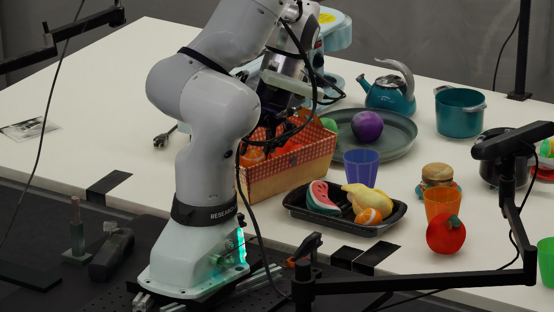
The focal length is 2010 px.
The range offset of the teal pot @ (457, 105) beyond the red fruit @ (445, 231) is 2.0 feet.
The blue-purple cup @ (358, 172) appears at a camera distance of 13.9 feet.
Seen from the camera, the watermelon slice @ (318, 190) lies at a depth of 13.7 feet.
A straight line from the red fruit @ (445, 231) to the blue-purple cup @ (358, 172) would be 1.1 feet long.
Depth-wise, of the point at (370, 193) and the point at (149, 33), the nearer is the point at (370, 193).
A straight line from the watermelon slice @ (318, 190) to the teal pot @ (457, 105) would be 1.9 feet long.
